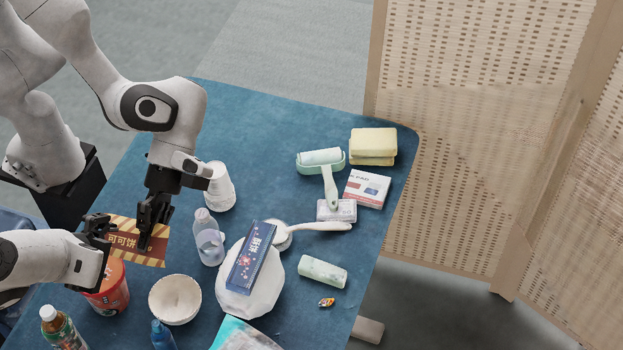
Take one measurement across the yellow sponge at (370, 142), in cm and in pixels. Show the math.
Real size ≈ 10.9 cm
Edges: (350, 142), (397, 142)
Size in the image = 397 − 350 = 47 px
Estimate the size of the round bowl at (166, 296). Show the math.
Real size ≈ 11.5 cm
Edges: (148, 299), (201, 299)
Size in the image = 201 − 148 = 53 px
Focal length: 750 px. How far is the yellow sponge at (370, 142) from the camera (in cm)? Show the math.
Depth = focal length × real size ÷ size in the image = 750 × 10.9 ÷ 47 = 173.9 cm
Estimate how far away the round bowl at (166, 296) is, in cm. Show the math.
Depth = focal length × real size ÷ size in the image = 750 × 11.5 ÷ 53 = 162.7 cm
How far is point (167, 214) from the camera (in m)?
1.53
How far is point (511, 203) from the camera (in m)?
2.05
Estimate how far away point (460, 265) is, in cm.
239.0
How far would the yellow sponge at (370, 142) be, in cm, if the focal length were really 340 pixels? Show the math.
Depth = focal length × real size ÷ size in the image = 340 × 10.9 ÷ 47 = 78.9 cm
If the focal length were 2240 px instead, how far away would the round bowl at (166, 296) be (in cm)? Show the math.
Depth = focal length × real size ÷ size in the image = 2240 × 11.5 ÷ 53 = 486.0 cm
